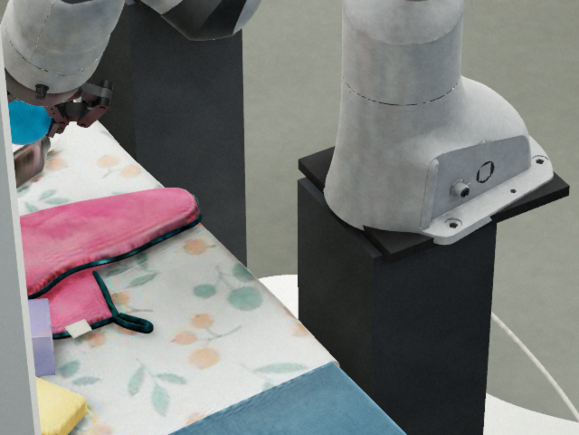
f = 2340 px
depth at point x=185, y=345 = 2.1 m
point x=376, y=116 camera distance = 2.1 m
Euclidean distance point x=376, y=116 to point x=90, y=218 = 0.3 m
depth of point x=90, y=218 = 2.2 m
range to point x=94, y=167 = 2.3 m
